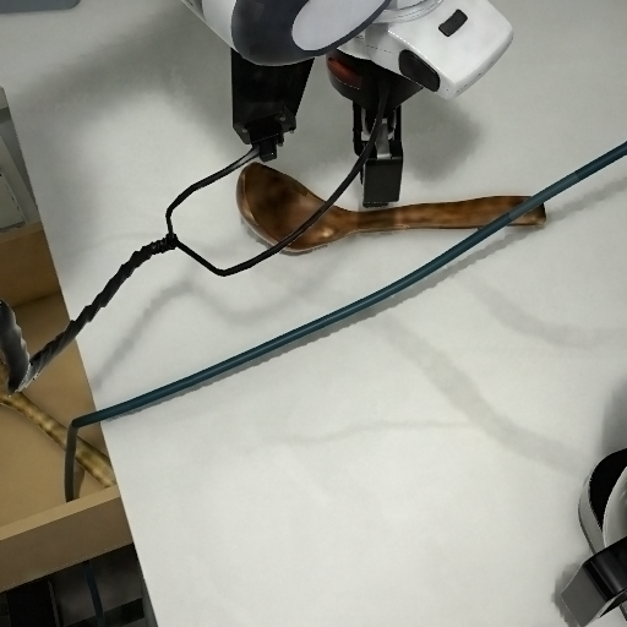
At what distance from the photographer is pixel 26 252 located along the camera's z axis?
102.7 centimetres

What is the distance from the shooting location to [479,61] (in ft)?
1.996

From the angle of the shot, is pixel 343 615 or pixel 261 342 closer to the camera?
pixel 343 615

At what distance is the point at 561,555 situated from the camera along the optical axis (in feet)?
2.415

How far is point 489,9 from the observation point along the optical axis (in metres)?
0.619

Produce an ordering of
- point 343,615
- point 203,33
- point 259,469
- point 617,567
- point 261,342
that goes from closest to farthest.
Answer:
1. point 617,567
2. point 343,615
3. point 259,469
4. point 261,342
5. point 203,33

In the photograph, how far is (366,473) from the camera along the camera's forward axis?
0.774m

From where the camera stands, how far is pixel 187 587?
28.97 inches

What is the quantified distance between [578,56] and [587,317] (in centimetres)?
29.7

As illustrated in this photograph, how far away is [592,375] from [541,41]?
1.220 feet

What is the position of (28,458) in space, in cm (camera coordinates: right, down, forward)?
(-29.1, 14.9, 100.7)

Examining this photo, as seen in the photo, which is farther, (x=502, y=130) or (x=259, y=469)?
(x=502, y=130)

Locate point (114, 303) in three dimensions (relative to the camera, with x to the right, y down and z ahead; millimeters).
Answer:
(-174, -9, 859)

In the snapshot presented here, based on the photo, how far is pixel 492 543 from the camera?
743 mm

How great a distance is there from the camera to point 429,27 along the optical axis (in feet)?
1.990

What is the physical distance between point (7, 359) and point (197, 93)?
1.726 feet

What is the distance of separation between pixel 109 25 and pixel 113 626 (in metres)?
1.012
